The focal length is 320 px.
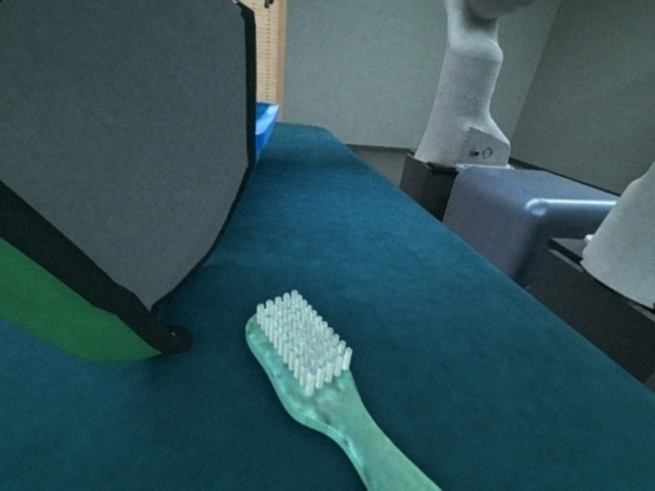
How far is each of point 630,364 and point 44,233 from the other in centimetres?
39.7

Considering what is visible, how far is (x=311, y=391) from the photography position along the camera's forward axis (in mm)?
152

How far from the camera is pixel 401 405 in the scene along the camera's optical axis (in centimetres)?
16.4

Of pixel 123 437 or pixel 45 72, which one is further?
pixel 123 437

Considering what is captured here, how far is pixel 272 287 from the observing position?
0.24 m

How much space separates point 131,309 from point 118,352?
41mm

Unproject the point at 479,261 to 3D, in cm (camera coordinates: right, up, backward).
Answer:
(15.0, -1.6, -31.7)

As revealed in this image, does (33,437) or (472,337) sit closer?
(33,437)

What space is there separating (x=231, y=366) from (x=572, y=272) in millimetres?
348

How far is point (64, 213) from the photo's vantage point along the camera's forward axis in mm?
117

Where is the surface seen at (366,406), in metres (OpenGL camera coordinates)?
(0.020, -0.081, -0.162)

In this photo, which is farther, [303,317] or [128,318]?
[303,317]

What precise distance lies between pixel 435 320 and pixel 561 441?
9.1cm

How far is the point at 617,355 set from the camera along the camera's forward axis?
0.940 ft

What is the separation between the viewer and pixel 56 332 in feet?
0.36

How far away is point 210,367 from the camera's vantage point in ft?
0.56

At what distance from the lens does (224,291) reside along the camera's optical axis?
0.761 ft
